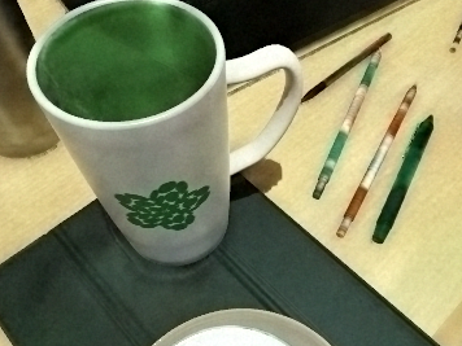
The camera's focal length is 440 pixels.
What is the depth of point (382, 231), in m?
0.320
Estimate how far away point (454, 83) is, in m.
0.415
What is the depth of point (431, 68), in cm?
42.6
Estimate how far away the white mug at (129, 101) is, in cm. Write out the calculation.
Actual size ≈ 13.2 cm
Opposite edges: (33, 44), (243, 169)
Size in the image = √((243 − 33)² + (169 − 44)²) = 244 px
Distance = focal length × actual size ÷ size in the image = 440 × 13.2 ÷ 244 = 23.8 cm
